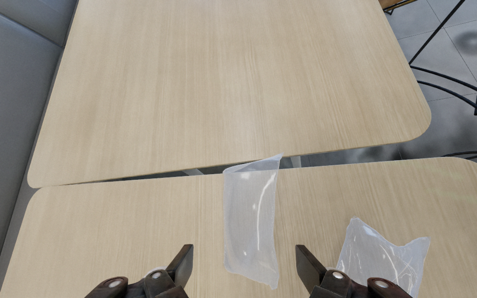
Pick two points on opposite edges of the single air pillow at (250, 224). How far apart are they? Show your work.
Actual size: about 14.8 cm
Endpoints: (249, 278), (253, 162)
Apparent size = sqrt((253 - 249)^2 + (278 - 162)^2) = 116 px
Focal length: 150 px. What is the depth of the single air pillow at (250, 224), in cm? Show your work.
Depth = focal length * actual size / apparent size = 150 * 14.8 / 116 = 19.1 cm
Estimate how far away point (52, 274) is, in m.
0.317
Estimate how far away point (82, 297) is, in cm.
28.8
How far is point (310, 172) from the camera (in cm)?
24.8
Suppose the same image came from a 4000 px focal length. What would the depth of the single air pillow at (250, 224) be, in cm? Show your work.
Depth = focal length * actual size / apparent size = 4000 * 14.8 / 116 = 510.3 cm
